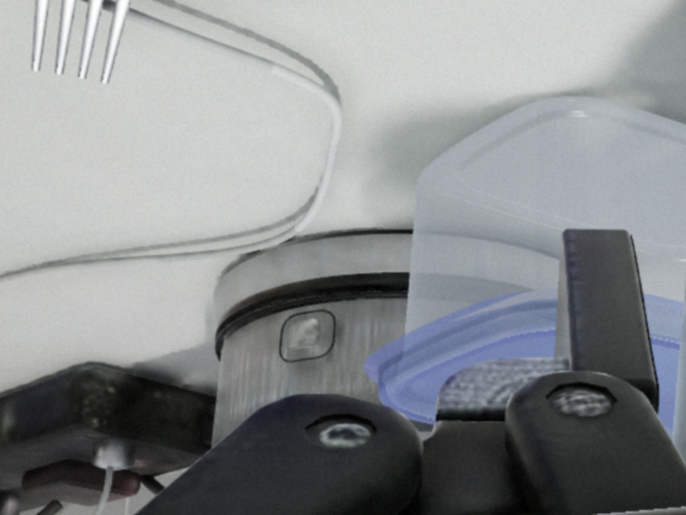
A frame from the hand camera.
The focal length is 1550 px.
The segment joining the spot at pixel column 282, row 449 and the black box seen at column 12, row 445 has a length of 0.66 m.
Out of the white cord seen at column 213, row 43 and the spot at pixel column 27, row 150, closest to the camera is the white cord seen at column 213, row 43.
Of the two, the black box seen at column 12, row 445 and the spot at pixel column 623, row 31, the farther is the black box seen at column 12, row 445.
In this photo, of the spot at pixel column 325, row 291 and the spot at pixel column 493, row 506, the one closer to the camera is the spot at pixel column 493, row 506.
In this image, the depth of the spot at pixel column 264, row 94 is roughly 0.46 m.
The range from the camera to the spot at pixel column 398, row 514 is 0.12 m.
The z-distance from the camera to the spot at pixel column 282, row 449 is 0.11 m.
